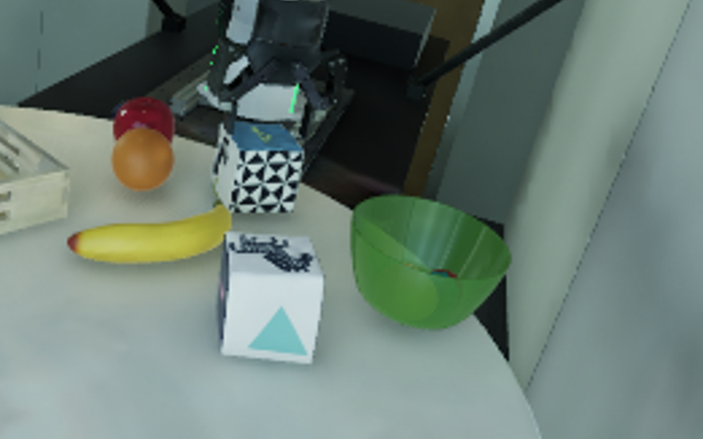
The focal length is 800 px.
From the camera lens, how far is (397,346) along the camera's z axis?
2.433ft

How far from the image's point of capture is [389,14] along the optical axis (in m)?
1.909

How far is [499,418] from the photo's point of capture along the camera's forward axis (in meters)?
0.688

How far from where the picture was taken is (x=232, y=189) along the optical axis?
2.848 feet

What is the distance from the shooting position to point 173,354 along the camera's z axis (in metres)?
0.647

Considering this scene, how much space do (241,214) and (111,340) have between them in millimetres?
280

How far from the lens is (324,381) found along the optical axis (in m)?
0.669

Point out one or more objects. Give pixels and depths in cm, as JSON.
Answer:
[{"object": "yellow banana", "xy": [195, 241], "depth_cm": 76.2}, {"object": "green bowl", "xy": [424, 241], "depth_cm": 84.0}, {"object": "zebra cube", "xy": [251, 321], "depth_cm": 65.0}, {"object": "orange fruit", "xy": [152, 154], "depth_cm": 84.0}]

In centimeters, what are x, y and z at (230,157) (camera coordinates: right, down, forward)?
(-13.8, -6.9, 87.4)

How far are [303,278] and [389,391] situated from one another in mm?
124

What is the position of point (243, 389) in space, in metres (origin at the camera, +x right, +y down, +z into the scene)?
(-0.088, 0.135, 0.633)

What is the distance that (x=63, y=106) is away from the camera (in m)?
1.204

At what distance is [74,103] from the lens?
1.224 metres
